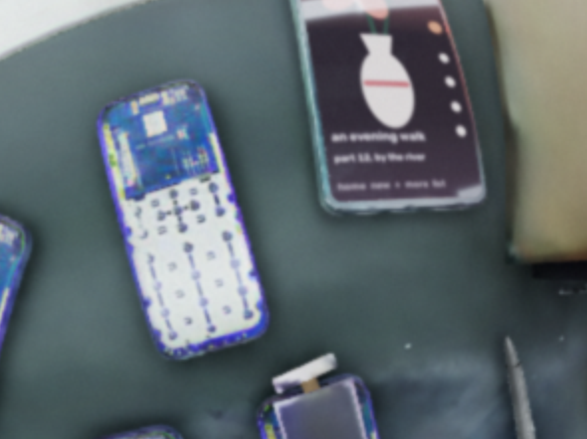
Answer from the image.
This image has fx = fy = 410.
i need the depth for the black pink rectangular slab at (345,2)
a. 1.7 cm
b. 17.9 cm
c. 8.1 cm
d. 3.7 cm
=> b
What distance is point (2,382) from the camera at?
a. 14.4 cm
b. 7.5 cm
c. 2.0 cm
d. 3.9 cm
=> a
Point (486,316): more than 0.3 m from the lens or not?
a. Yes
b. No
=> b
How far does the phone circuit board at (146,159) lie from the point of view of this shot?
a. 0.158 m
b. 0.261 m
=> a
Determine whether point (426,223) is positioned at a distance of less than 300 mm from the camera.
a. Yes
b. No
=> a
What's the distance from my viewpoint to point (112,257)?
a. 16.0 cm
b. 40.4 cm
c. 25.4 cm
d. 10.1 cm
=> a
